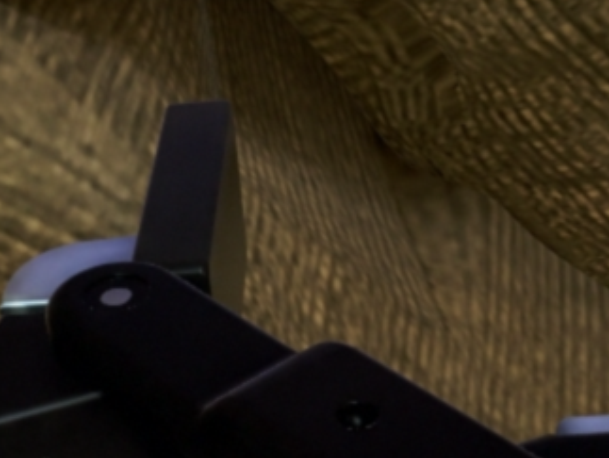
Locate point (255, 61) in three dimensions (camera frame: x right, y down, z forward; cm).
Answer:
(-0.9, -3.1, 24.7)

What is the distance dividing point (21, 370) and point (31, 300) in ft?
0.034

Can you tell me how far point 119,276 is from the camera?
11.5 centimetres

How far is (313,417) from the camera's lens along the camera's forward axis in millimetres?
90

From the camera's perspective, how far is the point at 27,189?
17.3 cm

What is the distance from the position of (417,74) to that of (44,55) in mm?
83

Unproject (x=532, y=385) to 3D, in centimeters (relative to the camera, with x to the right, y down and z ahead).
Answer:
(4.2, 2.9, 24.1)

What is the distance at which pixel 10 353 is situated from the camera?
11.6cm

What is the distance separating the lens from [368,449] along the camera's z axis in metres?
0.087

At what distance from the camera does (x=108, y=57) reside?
0.612ft

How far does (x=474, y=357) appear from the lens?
9.09 inches

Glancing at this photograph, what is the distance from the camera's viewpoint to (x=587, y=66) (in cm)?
20.9

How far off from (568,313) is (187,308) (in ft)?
0.519

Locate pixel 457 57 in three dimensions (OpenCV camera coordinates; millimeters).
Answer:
(26, -29, 223)

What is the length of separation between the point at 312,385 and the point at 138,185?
9.4 centimetres

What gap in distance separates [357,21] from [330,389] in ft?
0.495

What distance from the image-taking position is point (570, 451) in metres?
0.095
